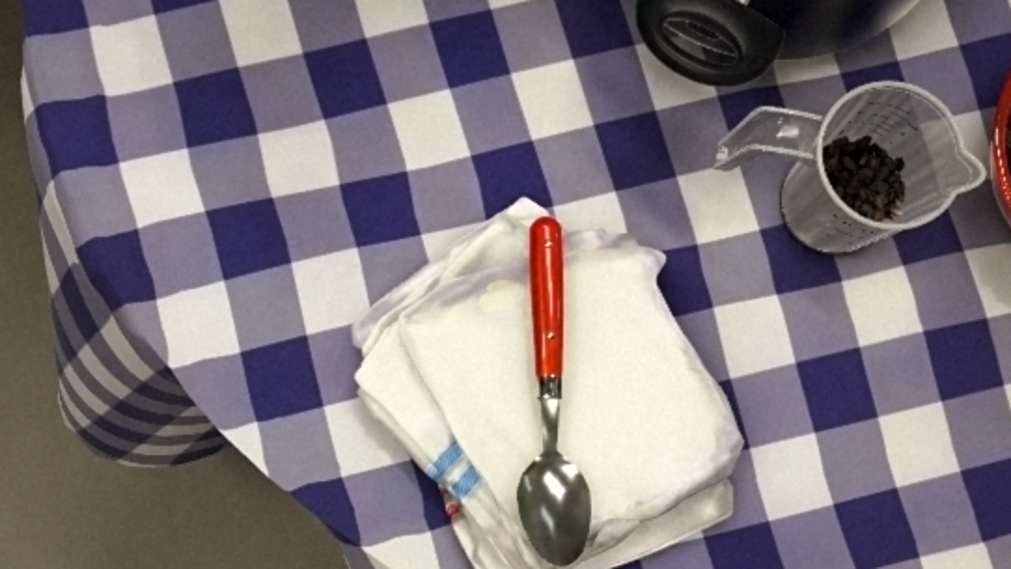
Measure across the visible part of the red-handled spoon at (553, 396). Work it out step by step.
Physical span ≈ 19.2 cm
Edges: (553, 218), (553, 565)
Apparent span = 565 - 218 = 347 px
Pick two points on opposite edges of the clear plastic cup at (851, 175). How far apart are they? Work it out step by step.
Physical span ≈ 7.8 cm
Edges: (828, 112), (875, 240)
Apparent span = √((875 - 828)² + (240 - 112)²) = 136 px
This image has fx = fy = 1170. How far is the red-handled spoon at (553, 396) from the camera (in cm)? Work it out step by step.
Depth = focal length · physical span / apparent span = 1170 · 19.2 / 347 = 64.7 cm
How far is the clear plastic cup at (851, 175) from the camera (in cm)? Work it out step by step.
Depth = focal length · physical span / apparent span = 1170 · 7.8 / 136 = 67.1 cm
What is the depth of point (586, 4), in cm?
73.5
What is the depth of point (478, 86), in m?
0.72
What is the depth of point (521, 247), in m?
0.68
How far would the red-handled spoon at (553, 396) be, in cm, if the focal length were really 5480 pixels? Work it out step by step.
Depth = focal length · physical span / apparent span = 5480 · 19.2 / 347 = 303.2 cm
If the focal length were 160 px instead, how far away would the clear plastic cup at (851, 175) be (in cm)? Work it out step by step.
Depth = focal length · physical span / apparent span = 160 · 7.8 / 136 = 9.2 cm
